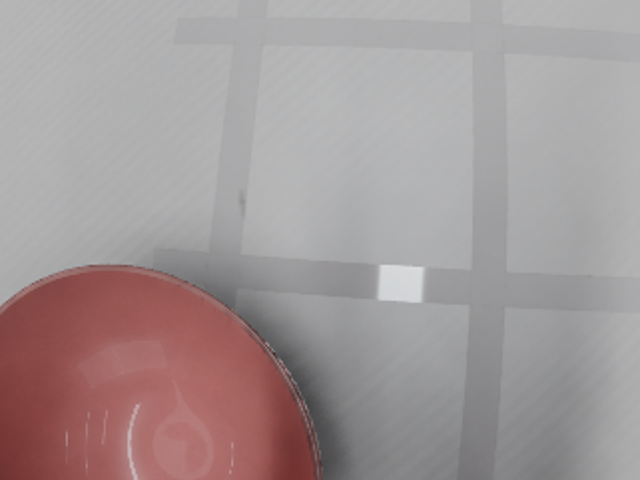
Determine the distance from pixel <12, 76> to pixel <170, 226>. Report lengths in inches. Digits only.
4.1

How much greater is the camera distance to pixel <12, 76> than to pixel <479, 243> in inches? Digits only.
1.6

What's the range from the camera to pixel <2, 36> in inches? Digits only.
10.3

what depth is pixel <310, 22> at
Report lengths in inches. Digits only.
9.3

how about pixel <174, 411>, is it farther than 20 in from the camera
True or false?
False.

